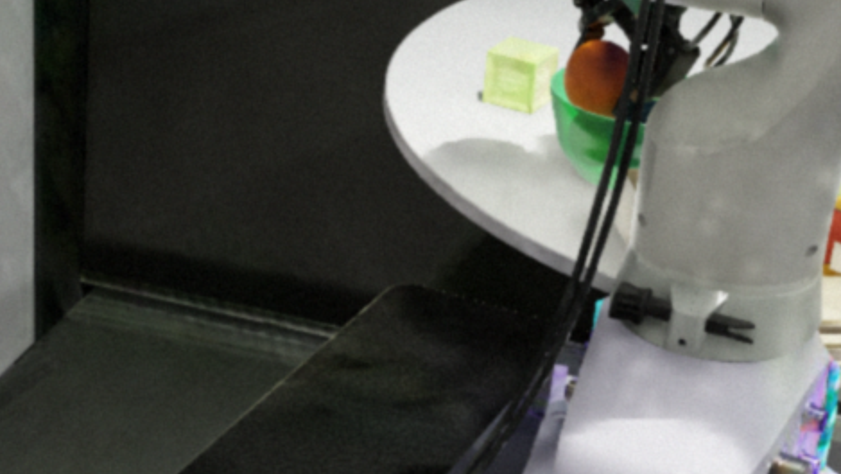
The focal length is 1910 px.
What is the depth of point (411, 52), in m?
1.982
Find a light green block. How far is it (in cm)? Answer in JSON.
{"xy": [529, 81], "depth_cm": 185.6}
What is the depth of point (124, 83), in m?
2.761
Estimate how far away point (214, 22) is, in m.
2.696
